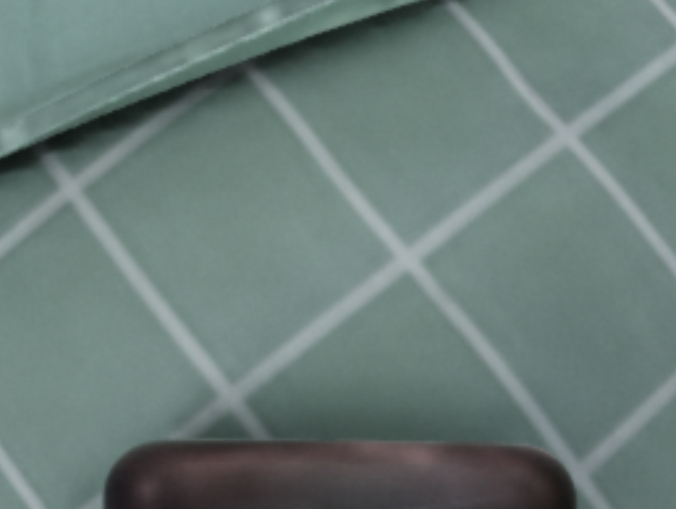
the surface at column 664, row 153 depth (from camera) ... 14.0 cm.
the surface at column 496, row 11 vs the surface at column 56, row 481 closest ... The surface at column 56, row 481.
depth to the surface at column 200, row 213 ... 13.5 cm.
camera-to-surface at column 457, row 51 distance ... 14.3 cm.
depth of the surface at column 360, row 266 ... 13.4 cm.
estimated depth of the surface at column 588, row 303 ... 13.4 cm.
